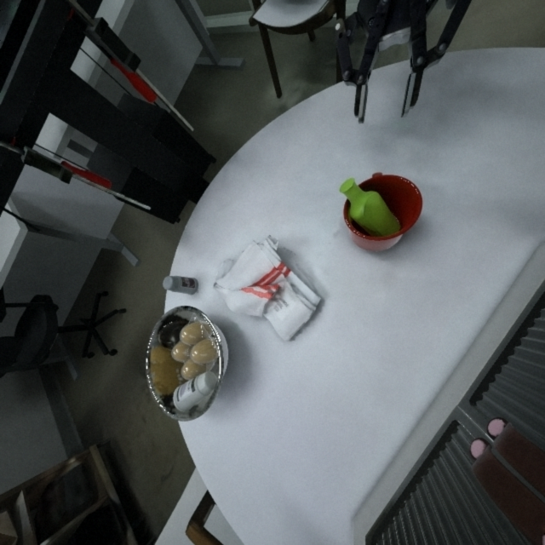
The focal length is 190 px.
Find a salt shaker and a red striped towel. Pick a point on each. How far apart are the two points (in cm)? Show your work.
Salt shaker: pixel (192, 388), depth: about 32.3 cm
Red striped towel: pixel (259, 269), depth: about 35.5 cm
Offset in the image plane: about 23.1 cm
Depth offset = 35.5 - 32.3 = 3.2 cm
Total distance = sqrt(offset in the image plane^2 + depth offset^2) = sqrt(23.1^2 + 3.2^2) = 23.3 cm
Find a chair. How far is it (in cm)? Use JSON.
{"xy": [289, 20], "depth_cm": 93.0}
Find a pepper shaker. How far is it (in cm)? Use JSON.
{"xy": [191, 288], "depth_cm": 45.0}
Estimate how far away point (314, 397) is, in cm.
32.2
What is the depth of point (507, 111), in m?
0.278
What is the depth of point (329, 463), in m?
0.297
